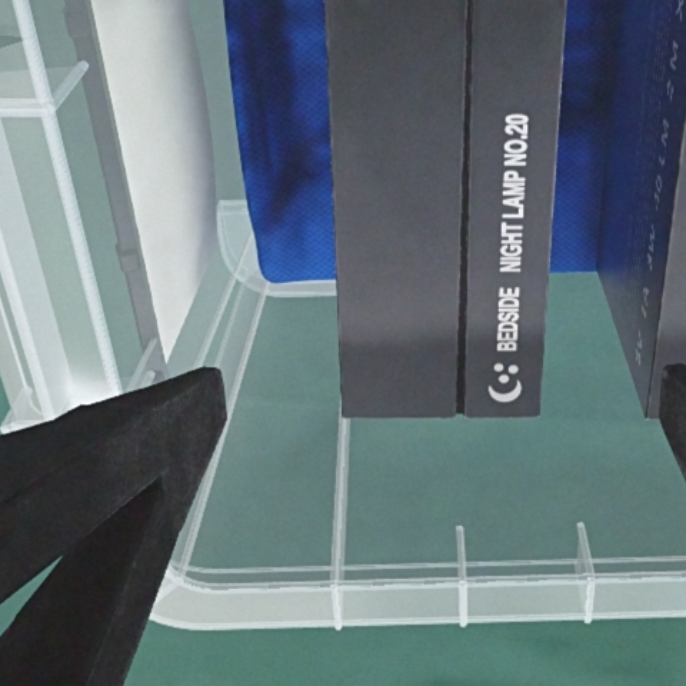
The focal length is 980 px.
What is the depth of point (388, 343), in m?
0.247
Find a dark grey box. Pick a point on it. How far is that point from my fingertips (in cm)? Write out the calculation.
Where the fingertips would meet: pixel (440, 375), depth ≈ 16.1 cm
Dark grey box: pixel (412, 97), depth ≈ 21.6 cm
Forward = object depth − fingertip depth = 21.6 − 16.1 = 5.5 cm
Right of the fingertips ≈ -0.6 cm
Down from the fingertips ≈ -5.9 cm
Total distance = √(forward² + right² + down²) = √(5.5² + (-0.6)² + (-5.9)²) = 8.1 cm
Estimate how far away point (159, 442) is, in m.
0.141
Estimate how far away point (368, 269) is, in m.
0.236
